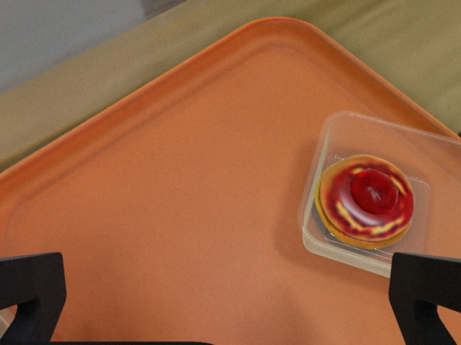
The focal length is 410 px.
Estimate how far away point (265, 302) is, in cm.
17.8
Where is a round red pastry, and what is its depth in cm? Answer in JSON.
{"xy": [356, 212], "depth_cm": 17.8}
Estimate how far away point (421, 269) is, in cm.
9.4
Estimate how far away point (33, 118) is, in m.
0.225
